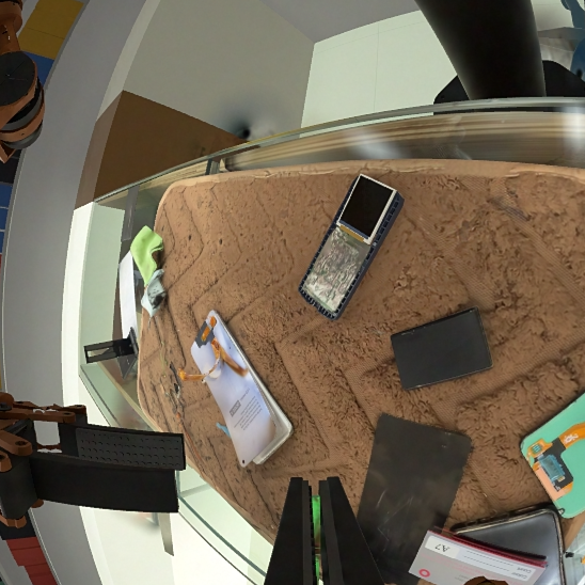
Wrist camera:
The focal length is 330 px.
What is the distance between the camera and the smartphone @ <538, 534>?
13.1 cm.
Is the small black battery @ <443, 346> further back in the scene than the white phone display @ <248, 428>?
No.
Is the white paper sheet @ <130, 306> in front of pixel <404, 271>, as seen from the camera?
No.
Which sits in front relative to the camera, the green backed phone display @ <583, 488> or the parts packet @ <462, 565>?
The green backed phone display.
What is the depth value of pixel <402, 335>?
21.9 cm.
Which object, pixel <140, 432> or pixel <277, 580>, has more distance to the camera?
Pixel <140, 432>.
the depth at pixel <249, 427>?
30.8 cm.
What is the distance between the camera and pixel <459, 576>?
15.7 cm.
